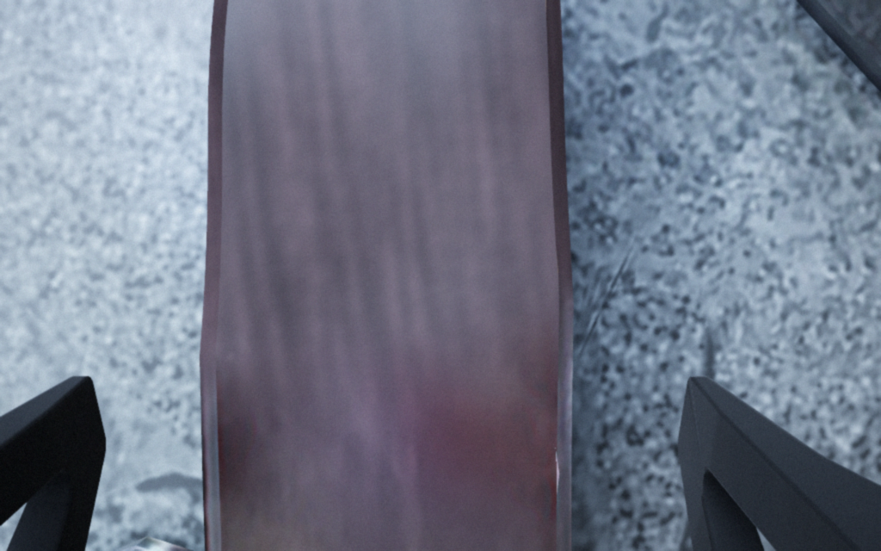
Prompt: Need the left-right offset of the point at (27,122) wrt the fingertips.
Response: 3.8 inches to the left.

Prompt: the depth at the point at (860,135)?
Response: ~10.2 inches.

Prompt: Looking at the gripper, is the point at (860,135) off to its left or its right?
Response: Right.

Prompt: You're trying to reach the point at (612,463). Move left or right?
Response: Right.

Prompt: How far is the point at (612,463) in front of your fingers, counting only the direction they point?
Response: ~2.8 inches.

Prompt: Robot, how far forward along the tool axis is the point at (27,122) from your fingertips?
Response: ~4.6 inches.

